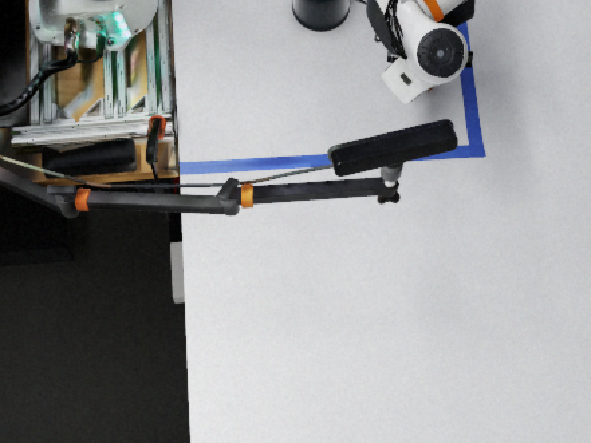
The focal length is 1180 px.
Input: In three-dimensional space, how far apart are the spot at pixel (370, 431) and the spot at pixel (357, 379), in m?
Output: 0.09
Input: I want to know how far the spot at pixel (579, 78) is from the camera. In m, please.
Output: 2.06
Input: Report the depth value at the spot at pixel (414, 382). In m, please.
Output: 1.86
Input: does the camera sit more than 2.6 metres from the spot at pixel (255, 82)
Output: no
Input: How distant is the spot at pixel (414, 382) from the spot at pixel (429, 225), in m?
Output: 0.27
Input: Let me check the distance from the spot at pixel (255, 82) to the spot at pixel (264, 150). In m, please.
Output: 0.13
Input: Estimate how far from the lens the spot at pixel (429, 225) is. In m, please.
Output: 1.96
